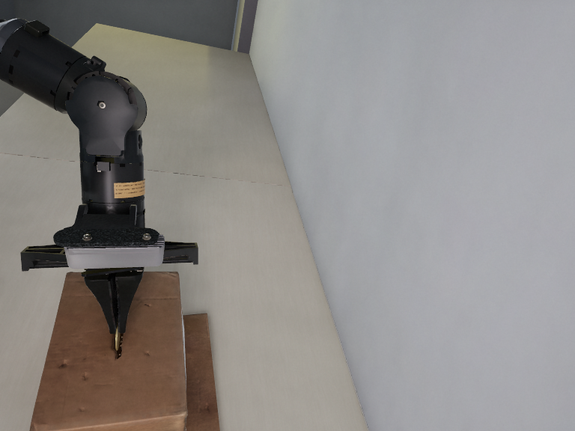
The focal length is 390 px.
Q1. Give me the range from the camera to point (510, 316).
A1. 31.5 cm

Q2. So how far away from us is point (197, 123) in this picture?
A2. 114.5 cm

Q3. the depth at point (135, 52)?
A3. 154.6 cm

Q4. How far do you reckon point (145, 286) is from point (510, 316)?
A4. 40.1 cm

